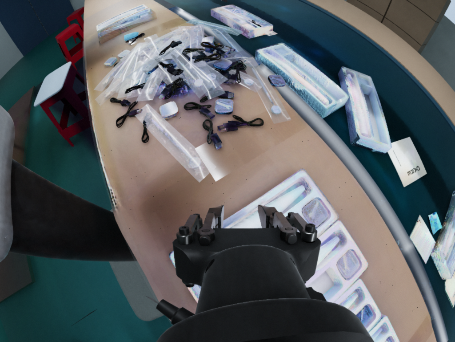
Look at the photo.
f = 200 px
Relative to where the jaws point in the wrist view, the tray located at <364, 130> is 11.9 centimeters up.
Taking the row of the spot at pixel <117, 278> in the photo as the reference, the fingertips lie above it.
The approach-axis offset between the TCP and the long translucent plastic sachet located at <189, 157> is 13.7 centimeters.
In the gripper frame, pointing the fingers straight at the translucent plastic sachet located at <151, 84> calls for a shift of 19.5 centimeters to the left and 22.1 centimeters up.
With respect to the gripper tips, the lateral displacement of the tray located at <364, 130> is 29.0 centimeters to the right.
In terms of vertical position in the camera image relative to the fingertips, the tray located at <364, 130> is further up.
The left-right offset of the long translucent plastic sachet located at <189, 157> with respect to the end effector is 8.9 centimeters to the left.
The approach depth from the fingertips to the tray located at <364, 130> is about 16.4 centimeters.
